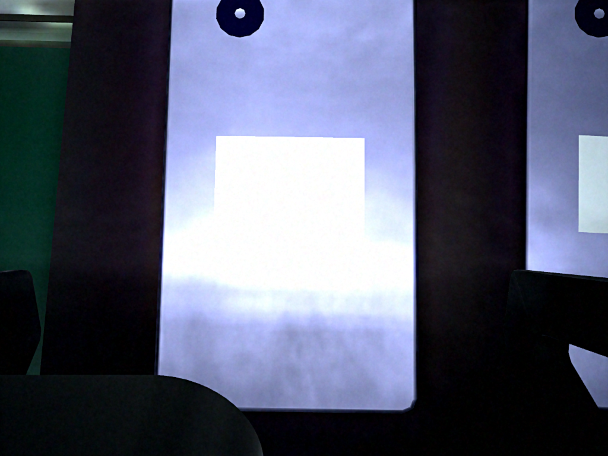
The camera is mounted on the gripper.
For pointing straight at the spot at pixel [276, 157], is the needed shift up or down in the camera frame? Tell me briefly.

Up, in the camera frame.

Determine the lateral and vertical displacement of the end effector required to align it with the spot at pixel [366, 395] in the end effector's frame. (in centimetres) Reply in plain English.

Needs 2.4 cm to the right and 5.1 cm down to point at the spot at pixel [366, 395].

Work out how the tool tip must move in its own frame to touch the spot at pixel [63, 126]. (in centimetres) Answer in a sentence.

The move is 6.6 cm to the left, 1.9 cm up and 7.7 cm forward.

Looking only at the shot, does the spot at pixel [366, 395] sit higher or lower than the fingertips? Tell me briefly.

In the shot, the spot at pixel [366, 395] appears lower than the fingertips.

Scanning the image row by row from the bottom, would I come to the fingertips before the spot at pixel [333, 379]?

No.

